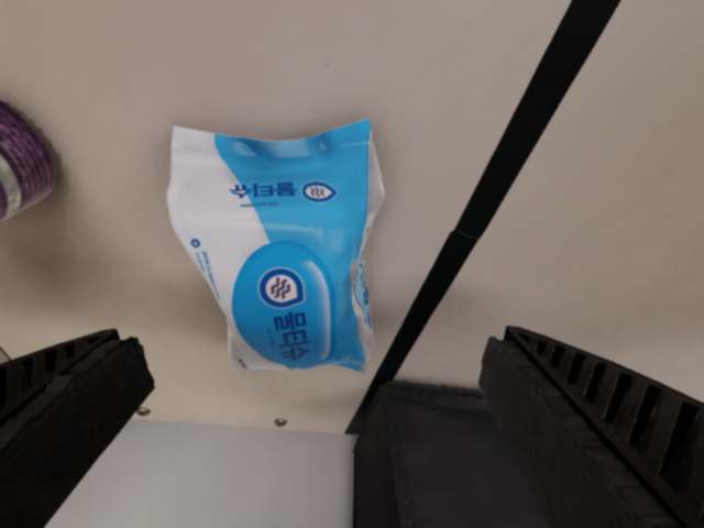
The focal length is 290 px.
Along the camera's viewing axis, the point at 415,266 is 18.5 cm out.
Along the camera's viewing axis, the point at 375,392 is 28.4 cm out.
Along the camera's viewing axis, the point at 328,274 is 11.5 cm out.
Along the camera's viewing axis, the point at 99,287 is 19.1 cm out.
Along the camera's viewing axis, the point at 92,432 is 6.5 cm out.
